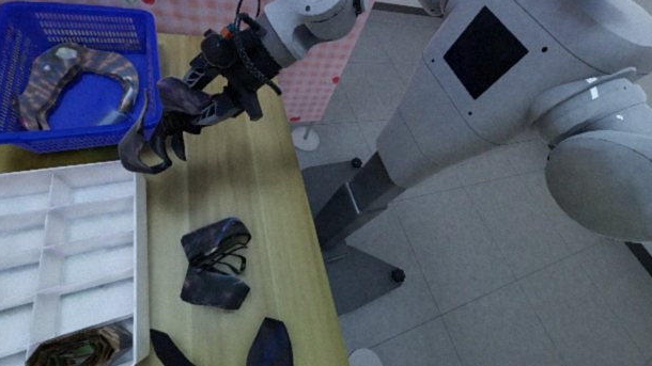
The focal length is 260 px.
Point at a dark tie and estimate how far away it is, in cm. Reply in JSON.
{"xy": [226, 287], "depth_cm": 45.6}
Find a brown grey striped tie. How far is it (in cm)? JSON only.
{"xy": [50, 76], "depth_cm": 55.7}
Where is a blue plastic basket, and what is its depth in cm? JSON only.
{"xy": [96, 118], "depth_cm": 57.4}
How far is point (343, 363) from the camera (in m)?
0.47
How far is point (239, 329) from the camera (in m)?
0.46
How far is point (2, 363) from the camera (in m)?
0.36
